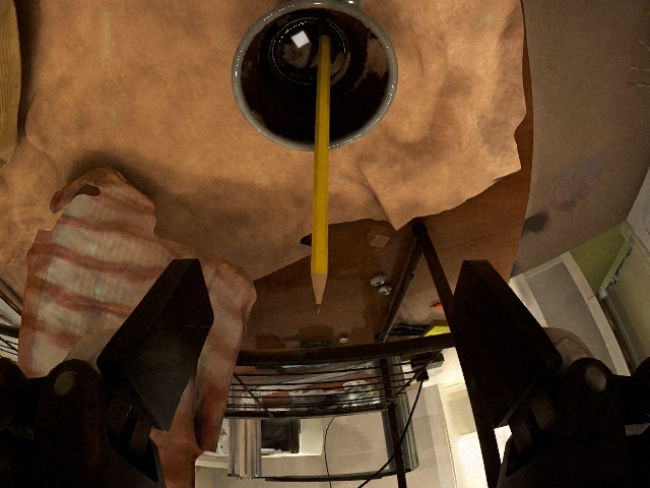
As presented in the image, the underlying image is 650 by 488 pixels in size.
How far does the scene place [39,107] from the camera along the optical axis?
151mm

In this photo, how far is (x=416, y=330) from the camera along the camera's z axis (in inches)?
20.45

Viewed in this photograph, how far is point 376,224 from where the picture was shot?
31.1 centimetres

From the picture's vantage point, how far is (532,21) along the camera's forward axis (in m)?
0.65

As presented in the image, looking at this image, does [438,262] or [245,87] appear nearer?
[245,87]

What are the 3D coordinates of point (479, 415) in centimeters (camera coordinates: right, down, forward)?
(11.9, 13.2, 17.5)

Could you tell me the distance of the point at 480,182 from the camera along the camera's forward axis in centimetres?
24.6

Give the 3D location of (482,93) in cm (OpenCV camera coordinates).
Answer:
(12.2, -11.6, 18.0)

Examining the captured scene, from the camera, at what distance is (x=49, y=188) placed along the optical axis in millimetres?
221

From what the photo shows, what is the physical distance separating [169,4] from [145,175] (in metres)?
0.15

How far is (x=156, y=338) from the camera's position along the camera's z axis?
0.05m

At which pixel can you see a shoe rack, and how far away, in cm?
(445, 295), 25.0 cm

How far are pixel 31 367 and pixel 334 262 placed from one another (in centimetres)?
32.6

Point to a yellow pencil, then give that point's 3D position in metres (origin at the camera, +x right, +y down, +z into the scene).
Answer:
[322, 109], at (-0.001, -0.068, 0.135)

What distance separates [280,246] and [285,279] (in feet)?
0.22

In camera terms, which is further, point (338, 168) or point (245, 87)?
point (338, 168)

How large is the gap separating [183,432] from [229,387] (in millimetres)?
48

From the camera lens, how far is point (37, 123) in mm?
157

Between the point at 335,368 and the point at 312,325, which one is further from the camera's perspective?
the point at 335,368
